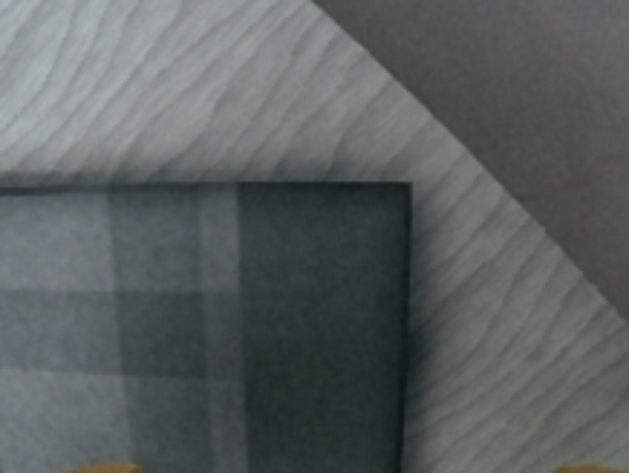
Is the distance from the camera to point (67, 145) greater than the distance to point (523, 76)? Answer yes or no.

No

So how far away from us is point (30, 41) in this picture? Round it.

0.10 m

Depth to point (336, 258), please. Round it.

0.10 m

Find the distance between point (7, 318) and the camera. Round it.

0.10 m

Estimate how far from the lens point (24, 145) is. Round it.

0.11 m

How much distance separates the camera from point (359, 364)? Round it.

0.10 m

